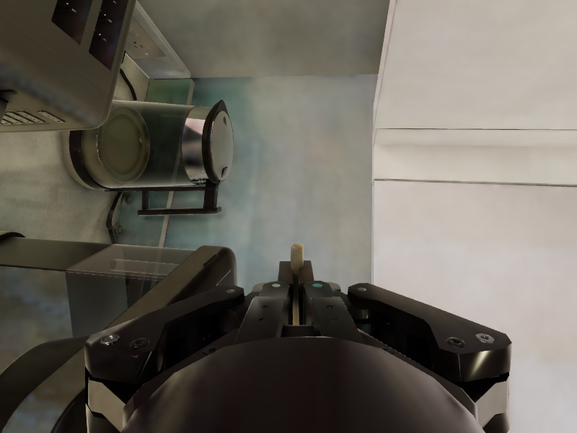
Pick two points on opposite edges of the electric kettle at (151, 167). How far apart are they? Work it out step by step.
Physical size ≈ 20.4 cm
Edges: (151, 102), (151, 215)
Size in pixels = 215 − 102 = 113 px
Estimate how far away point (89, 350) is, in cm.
9.5
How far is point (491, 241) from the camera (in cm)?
25.3
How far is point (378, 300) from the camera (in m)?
0.127
